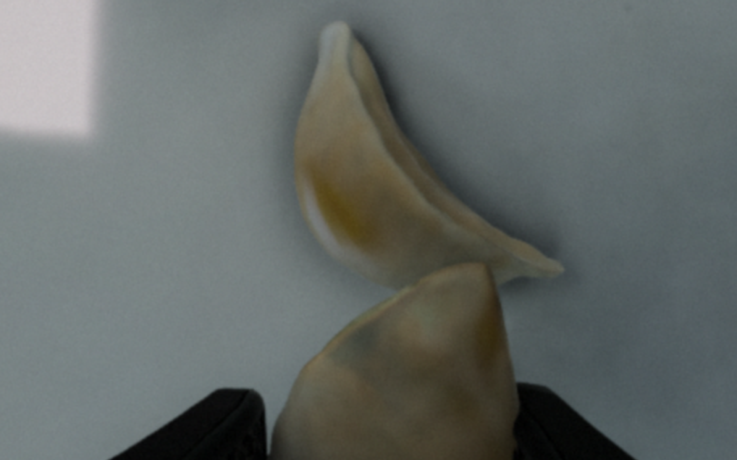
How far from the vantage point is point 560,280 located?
0.15 metres

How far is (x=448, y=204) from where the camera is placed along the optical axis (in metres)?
0.13

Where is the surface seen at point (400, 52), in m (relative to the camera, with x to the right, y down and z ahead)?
(0.006, -0.033, 0.144)

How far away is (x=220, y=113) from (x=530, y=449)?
0.303ft

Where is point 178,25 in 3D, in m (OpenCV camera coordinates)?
(-0.033, -0.036, 0.140)

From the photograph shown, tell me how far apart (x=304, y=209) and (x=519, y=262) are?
3.8 cm

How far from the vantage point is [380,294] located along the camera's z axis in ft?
0.49

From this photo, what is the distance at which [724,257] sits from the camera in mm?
156

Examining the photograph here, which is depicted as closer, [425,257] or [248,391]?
[248,391]

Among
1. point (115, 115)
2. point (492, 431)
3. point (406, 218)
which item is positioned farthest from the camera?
point (115, 115)

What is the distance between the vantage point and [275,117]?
0.471ft

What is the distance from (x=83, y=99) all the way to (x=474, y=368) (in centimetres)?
9.5

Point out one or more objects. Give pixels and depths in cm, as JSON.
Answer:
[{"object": "tan dumpling", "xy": [411, 209], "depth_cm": 11.8}]

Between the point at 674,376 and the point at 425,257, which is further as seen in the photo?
the point at 674,376

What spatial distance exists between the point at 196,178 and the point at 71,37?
0.03 meters

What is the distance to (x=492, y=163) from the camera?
148 millimetres

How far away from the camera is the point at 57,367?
145mm

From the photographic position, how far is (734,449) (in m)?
0.16
